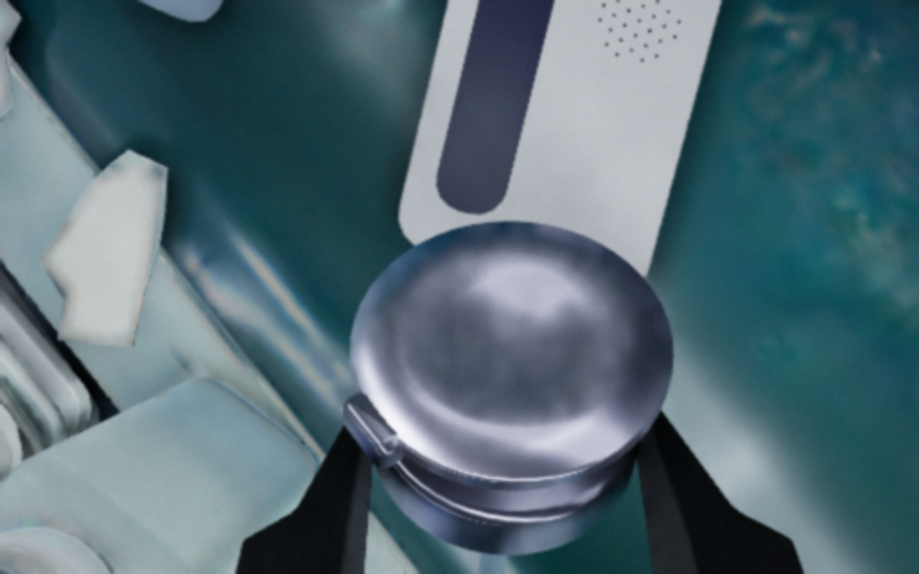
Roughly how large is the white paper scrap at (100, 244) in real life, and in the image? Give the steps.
Actual span ≈ 6.6 cm
Endpoints: (75, 342), (126, 150)
Span in the image = √((126 - 75)² + (342 - 150)²) = 199 px
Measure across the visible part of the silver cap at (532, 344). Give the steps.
Actual span ≈ 4.6 cm
Endpoints: (402, 510), (609, 249)
Span in the image = √((609 - 402)² + (510 - 249)²) = 333 px
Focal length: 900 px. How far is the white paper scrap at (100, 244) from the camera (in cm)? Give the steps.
Distance from the camera = focal length · actual span / span in the image = 900 · 6.6 / 199 = 29.8 cm
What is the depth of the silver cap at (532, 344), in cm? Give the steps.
Distance from the camera = focal length · actual span / span in the image = 900 · 4.6 / 333 = 12.4 cm
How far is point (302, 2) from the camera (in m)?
0.289
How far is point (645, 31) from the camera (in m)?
0.268
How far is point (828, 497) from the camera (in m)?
0.280
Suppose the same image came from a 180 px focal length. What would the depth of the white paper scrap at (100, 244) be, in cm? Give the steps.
Distance from the camera = focal length · actual span / span in the image = 180 · 6.6 / 199 = 6.0 cm
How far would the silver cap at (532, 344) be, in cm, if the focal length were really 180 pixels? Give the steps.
Distance from the camera = focal length · actual span / span in the image = 180 · 4.6 / 333 = 2.5 cm
